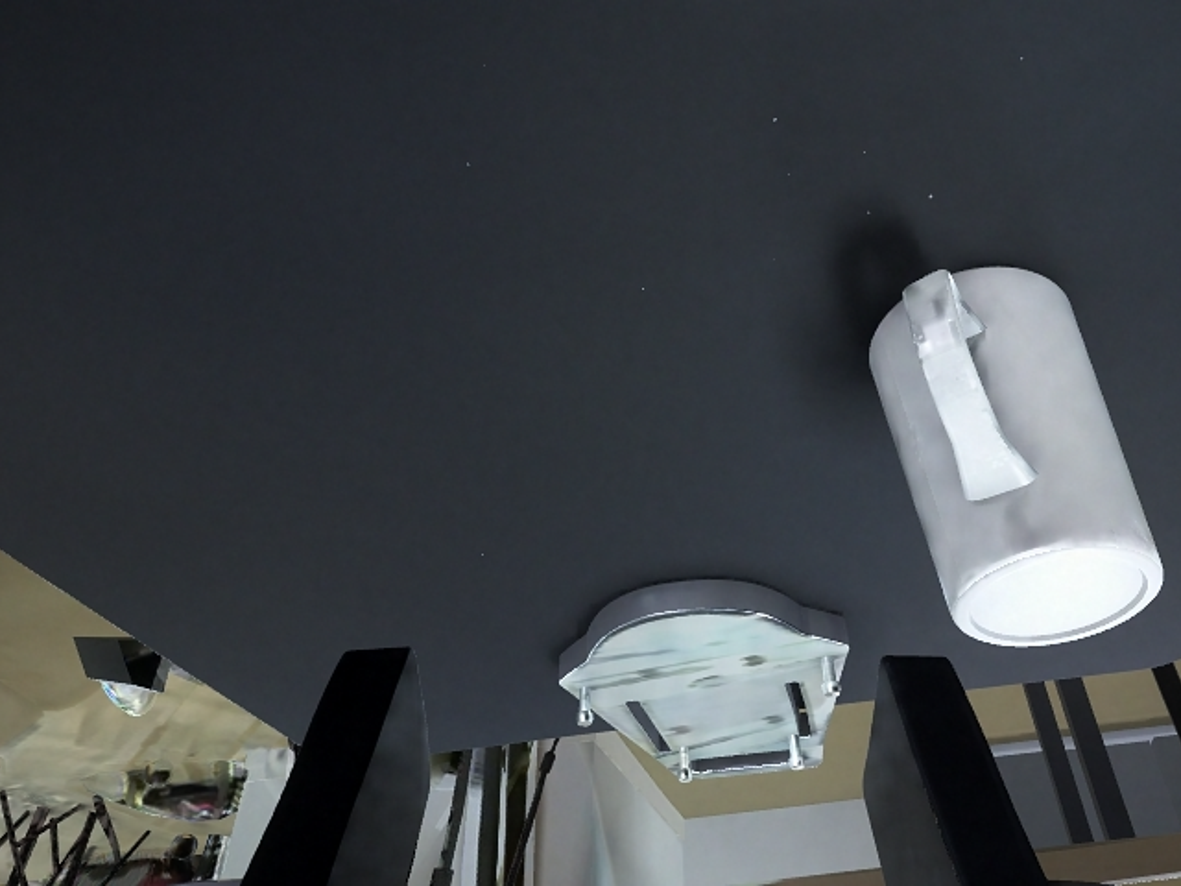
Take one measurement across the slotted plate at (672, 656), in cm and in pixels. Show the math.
Actual size ≈ 17.9 cm
Opposite edges: (559, 681), (839, 681)
Size in pixels = 839 - 559 = 280 px
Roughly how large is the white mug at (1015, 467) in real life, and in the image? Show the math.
Actual size ≈ 14.0 cm
Opposite edges: (951, 275), (1073, 640)
Size in pixels = √((1073 - 951)² + (640 - 275)²) = 385 px
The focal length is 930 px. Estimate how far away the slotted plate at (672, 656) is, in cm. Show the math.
Depth = focal length · actual size / size in pixels = 930 · 17.9 / 280 = 59.5 cm
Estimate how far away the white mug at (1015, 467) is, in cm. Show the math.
Depth = focal length · actual size / size in pixels = 930 · 14.0 / 385 = 33.8 cm
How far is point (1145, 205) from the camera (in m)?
0.35
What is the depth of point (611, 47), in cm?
29.3
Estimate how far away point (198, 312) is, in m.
0.38
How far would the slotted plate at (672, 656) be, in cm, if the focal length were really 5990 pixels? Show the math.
Depth = focal length · actual size / size in pixels = 5990 · 17.9 / 280 = 382.9 cm
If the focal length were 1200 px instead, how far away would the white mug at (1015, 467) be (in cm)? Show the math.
Depth = focal length · actual size / size in pixels = 1200 · 14.0 / 385 = 43.6 cm
